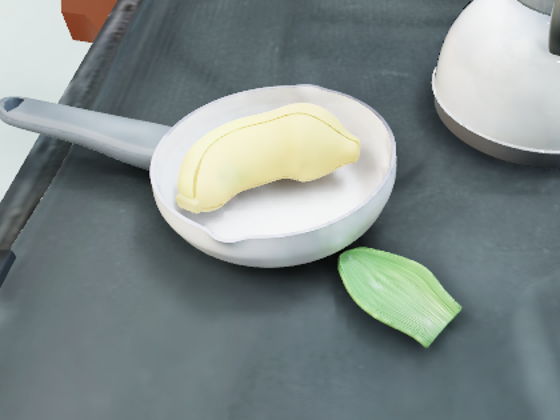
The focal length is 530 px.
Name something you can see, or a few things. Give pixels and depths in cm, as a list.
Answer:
- yellow toy food (247, 164): 26.0 cm

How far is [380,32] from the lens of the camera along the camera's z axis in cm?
39.9

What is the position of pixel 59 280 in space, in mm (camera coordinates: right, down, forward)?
(-96, 32, 255)

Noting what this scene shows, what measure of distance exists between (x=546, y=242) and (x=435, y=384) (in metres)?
0.10

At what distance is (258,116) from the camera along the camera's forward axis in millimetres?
269

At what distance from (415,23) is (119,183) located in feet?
0.83

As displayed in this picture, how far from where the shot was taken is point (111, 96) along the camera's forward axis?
357 mm

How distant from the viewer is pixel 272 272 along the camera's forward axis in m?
0.25

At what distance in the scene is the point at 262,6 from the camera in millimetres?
437

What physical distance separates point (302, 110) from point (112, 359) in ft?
0.45

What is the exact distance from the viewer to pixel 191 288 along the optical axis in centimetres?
24.5

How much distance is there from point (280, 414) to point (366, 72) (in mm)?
242

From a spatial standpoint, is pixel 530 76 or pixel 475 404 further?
pixel 530 76

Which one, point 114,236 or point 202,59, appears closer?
point 114,236

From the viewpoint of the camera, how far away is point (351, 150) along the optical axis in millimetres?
261

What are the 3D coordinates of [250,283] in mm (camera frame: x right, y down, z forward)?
(-12, 33, 244)

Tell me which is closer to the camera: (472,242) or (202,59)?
(472,242)

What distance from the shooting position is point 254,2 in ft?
1.45
